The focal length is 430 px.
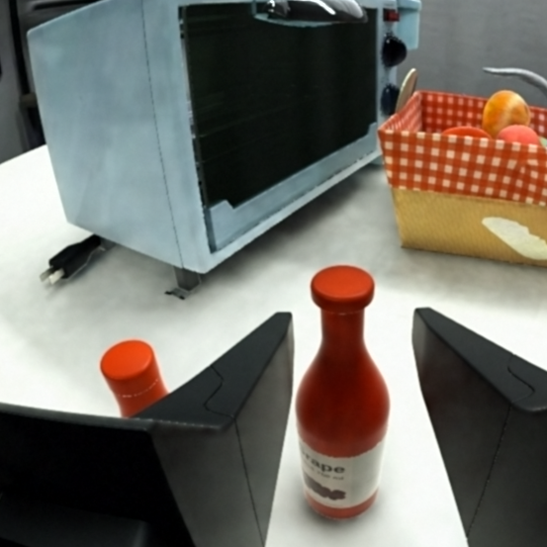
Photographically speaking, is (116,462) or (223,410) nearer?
(116,462)

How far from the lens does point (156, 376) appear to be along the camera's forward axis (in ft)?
0.441

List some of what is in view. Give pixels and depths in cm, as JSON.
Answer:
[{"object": "red bottle", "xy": [351, 446], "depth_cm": 12.3}, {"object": "red checkered basket", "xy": [436, 206], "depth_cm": 29.1}, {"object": "light blue toaster oven", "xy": [304, 79], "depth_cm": 29.7}]

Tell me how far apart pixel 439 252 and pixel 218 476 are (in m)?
0.305

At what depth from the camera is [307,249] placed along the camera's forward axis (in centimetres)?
34.3

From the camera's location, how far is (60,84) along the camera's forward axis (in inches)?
10.62

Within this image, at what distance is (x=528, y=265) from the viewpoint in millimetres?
294

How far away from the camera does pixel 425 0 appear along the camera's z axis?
98.0cm

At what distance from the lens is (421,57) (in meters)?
1.072

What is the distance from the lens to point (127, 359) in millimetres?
132

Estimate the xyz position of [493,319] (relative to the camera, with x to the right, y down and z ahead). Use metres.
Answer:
(0.139, 0.030, 0.247)

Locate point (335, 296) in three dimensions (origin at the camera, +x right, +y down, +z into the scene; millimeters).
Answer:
(15, 6, 103)

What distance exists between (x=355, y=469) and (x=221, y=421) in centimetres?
9.2

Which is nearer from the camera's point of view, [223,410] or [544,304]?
[223,410]

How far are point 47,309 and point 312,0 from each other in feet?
0.949

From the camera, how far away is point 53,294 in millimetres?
320

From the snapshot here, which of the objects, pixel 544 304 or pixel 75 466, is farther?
pixel 544 304

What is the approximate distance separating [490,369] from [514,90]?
1203 millimetres
